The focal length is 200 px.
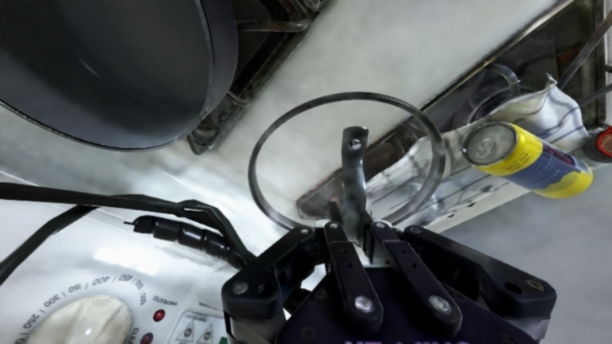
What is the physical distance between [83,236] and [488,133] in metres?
0.42

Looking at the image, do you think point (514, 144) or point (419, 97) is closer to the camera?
point (514, 144)

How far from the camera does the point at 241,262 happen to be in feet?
0.39

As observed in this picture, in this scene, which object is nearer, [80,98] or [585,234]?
[80,98]

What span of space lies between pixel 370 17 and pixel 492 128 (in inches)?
7.31

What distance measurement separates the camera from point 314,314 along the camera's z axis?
71 mm

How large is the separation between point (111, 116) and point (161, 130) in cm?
4.6

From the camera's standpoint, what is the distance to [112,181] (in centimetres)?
24.5

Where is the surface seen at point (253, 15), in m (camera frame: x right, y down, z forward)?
(-0.058, -0.173, 0.220)

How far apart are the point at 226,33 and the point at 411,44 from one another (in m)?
0.20

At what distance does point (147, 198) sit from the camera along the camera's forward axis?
0.10 meters

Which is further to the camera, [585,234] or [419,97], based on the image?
[585,234]

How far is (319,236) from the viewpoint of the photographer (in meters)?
0.12

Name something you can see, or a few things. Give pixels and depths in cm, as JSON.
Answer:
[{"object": "grate", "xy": [606, 24], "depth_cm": 19.0}]

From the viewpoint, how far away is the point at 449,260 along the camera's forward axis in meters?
0.10

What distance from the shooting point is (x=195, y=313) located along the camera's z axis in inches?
8.17

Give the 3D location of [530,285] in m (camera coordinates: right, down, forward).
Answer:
(0.087, 0.044, 0.077)

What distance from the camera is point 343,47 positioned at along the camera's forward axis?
0.730ft
